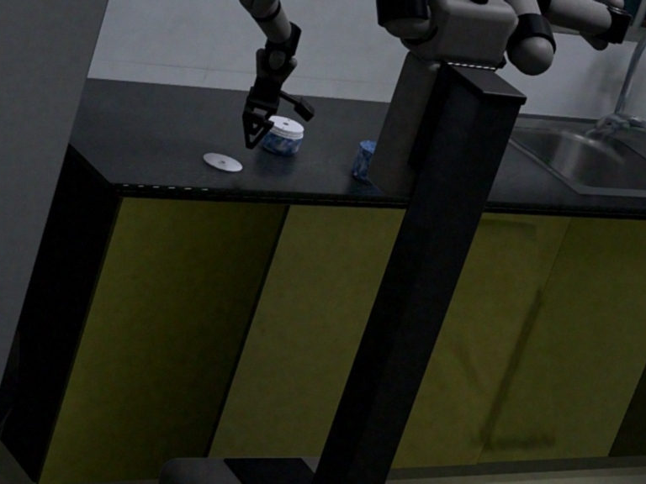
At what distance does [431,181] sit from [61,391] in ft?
3.064

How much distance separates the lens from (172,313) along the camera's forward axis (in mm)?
4429

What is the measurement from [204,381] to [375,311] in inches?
22.54

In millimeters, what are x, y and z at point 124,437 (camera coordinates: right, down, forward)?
(-427, 420, 4525)

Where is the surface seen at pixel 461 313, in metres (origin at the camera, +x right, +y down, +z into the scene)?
(0.321, 0.165, 4.900)

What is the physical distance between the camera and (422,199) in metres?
4.050

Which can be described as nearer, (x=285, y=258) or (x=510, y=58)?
(x=510, y=58)

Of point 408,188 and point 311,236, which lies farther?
point 311,236

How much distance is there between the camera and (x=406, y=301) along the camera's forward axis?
13.375 ft

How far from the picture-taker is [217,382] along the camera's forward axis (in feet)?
15.076

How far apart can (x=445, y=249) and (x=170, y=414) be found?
845 mm

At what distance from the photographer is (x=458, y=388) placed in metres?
5.022

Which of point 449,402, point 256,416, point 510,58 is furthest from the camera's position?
point 449,402

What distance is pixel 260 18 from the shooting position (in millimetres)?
4112

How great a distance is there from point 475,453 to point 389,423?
1.011 metres

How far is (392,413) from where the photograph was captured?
419.1 cm

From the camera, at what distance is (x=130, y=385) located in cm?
446.3

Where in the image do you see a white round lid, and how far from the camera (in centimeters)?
[218, 159], 442.7 centimeters
